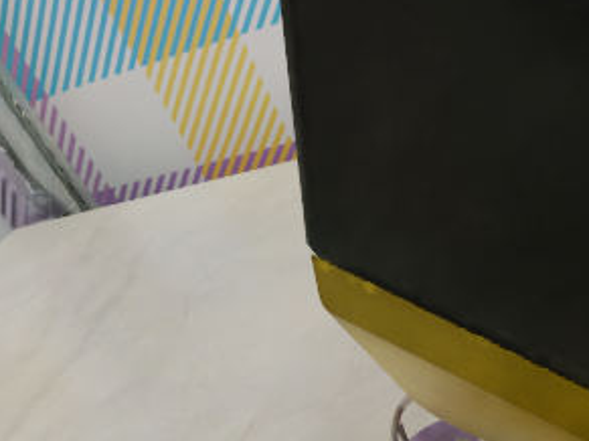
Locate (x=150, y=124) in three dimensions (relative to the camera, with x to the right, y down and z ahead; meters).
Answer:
(-0.106, -0.077, 0.610)

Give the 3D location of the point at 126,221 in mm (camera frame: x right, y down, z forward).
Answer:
(-103, -1, 516)

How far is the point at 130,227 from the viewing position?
0.502 metres

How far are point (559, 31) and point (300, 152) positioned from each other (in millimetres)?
26

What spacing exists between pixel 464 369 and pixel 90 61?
571 mm

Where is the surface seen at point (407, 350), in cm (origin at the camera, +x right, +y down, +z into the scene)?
(1.1, 1.2, 6.9)

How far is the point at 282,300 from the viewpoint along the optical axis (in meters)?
0.335

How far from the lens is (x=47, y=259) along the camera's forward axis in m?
0.514

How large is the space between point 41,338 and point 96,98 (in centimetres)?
25.6

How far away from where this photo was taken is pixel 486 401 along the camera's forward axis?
6.9 centimetres

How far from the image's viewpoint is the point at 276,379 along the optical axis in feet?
0.940

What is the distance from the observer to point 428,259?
6.3 centimetres

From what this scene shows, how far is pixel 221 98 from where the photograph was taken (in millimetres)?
573

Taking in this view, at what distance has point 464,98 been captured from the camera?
57 millimetres

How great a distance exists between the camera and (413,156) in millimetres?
61
